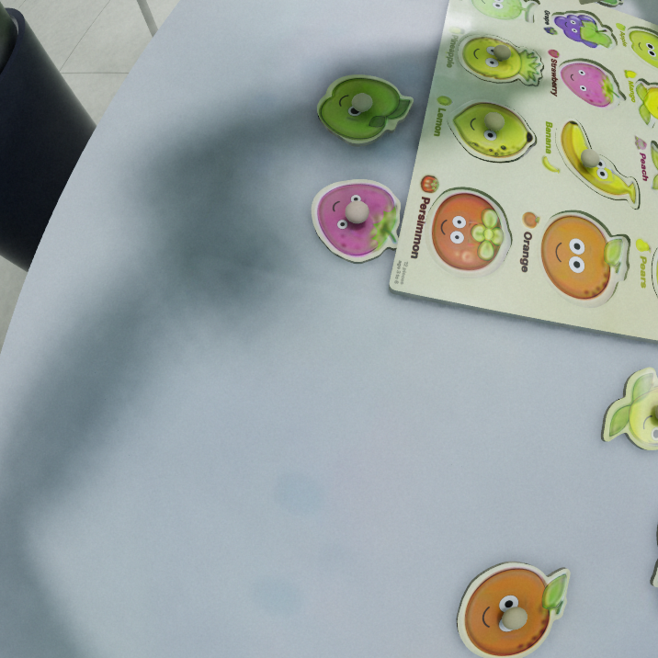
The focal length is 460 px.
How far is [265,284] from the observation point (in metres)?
0.243

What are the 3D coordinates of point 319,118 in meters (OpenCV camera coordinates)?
(-0.008, -0.128, 0.263)

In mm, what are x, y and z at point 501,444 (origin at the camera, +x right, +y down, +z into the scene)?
(84, 60, 216)

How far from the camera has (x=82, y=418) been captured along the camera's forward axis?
23.3 cm

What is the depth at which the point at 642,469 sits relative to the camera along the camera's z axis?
0.204 metres

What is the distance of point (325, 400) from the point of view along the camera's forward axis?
0.228 m

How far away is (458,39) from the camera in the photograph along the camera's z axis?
10.59 inches

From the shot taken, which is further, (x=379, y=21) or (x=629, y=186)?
(x=379, y=21)

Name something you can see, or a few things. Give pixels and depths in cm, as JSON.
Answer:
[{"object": "pale yellow puzzle board", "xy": [629, 104], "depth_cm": 24.9}]

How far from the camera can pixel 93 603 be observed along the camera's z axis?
20.9 cm

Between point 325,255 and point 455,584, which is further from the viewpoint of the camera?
point 325,255

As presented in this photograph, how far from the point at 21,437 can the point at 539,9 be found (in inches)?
18.77

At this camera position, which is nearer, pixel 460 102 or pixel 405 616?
pixel 405 616

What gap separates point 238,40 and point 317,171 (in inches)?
5.37

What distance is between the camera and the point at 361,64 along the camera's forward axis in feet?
0.900

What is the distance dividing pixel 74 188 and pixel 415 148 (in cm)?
22.5

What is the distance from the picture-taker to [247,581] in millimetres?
210

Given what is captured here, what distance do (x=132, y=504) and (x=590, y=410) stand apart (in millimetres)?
246
